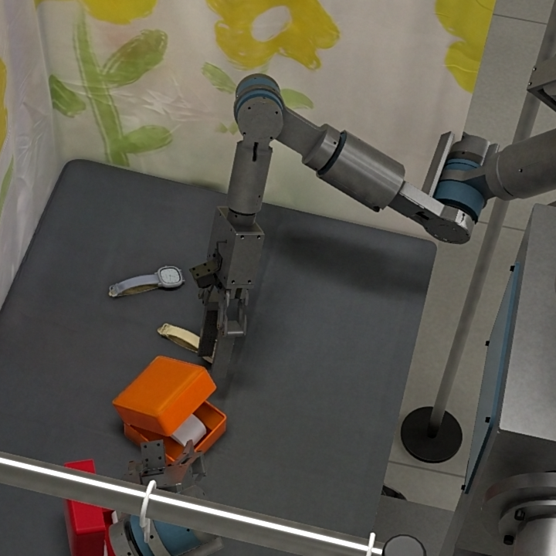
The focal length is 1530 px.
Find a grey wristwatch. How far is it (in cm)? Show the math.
Location: (176, 279)
Endpoints: (109, 287), (182, 274)
Size in the image = √((182 - 109)² + (287 - 274)²) = 74 px
True size ≈ 10.7 cm
Depth = focal length · true size / size in the image = 1530 · 10.7 / 74 = 221.2 cm
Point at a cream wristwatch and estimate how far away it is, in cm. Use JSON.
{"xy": [180, 335], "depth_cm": 215.3}
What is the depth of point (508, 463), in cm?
147.6
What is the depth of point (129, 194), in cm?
231.3
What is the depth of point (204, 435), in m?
2.088
